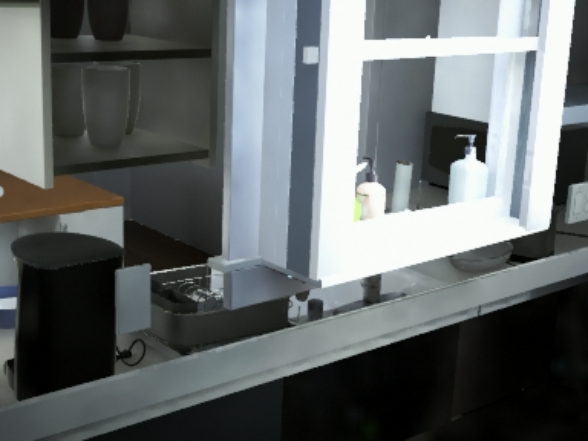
1. nearer the camera? the white paper towel roll at (401, 181) or the white pump soap bottle at (472, 181)
Use a full sentence.
Of the two, the white paper towel roll at (401, 181) and the white pump soap bottle at (472, 181), the one nearest the camera is the white pump soap bottle.
2. I'm trying to figure out how much farther back the point at (418, 271) is than the point at (121, 279). Any idea? Use a full sentence.
The point at (418, 271) sits deeper in the scene than the point at (121, 279), by 101 cm.
3. Measure the straight-line distance from the white paper towel roll at (401, 181) to the white pump soap bottle at (472, 181). Use a full sentence.
The vector from the white paper towel roll at (401, 181) to the white pump soap bottle at (472, 181) has a length of 52 cm.
4. For the point at (150, 351) and the point at (101, 149), which is farther from the camera? Use a full sentence.
Looking at the point at (150, 351) and the point at (101, 149), the one further back is the point at (150, 351).
5. How far back from the lens is the point at (74, 239)? Tell me briefly.
The camera depth at the point at (74, 239) is 199 cm.
